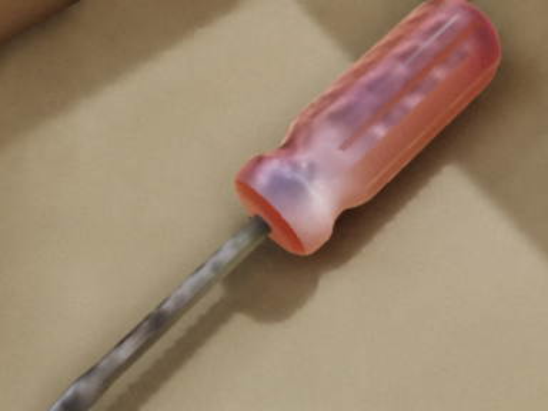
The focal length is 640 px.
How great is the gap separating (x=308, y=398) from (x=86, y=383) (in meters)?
0.052

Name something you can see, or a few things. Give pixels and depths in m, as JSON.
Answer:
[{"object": "red screwdriver", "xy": [320, 153], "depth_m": 0.153}]

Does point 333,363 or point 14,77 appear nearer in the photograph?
point 333,363

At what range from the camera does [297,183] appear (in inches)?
5.86

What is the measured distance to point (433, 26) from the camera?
162 millimetres

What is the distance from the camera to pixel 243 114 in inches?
7.62

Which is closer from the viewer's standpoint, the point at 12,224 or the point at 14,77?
the point at 12,224

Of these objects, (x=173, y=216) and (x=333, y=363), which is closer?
(x=333, y=363)

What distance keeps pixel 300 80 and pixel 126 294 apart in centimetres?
8.2

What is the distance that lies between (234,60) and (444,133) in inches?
2.76

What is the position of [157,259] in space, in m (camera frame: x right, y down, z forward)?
(-0.032, 0.015, 0.177)

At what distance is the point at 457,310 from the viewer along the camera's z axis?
0.158 meters

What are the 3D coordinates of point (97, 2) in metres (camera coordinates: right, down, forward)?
(-0.060, -0.070, 0.223)

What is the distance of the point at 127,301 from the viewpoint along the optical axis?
17.3 centimetres

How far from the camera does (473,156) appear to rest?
0.579 feet

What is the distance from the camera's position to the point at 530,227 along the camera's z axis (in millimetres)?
165

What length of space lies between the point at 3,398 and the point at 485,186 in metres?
0.138

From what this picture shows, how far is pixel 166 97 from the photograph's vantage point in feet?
0.658
